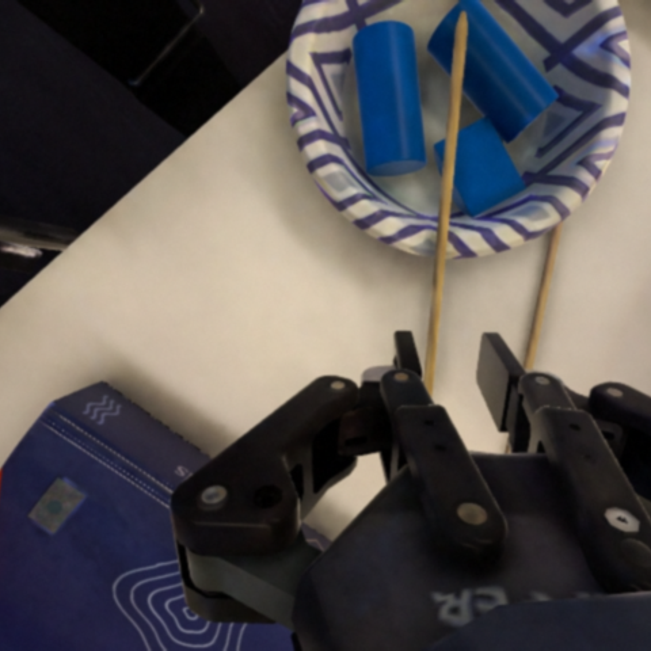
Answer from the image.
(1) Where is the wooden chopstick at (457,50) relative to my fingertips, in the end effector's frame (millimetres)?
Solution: right: 4 millimetres, up: 109 millimetres, forward: 33 millimetres
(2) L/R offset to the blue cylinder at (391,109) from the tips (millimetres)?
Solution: left: 19 millimetres
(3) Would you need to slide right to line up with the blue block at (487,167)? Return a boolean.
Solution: true
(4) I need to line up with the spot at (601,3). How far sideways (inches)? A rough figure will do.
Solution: right: 3 inches
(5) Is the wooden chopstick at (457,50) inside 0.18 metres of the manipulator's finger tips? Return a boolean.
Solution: true
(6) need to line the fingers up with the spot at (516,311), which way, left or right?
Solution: right
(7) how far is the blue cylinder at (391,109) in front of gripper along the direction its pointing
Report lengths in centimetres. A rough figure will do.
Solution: 6 centimetres
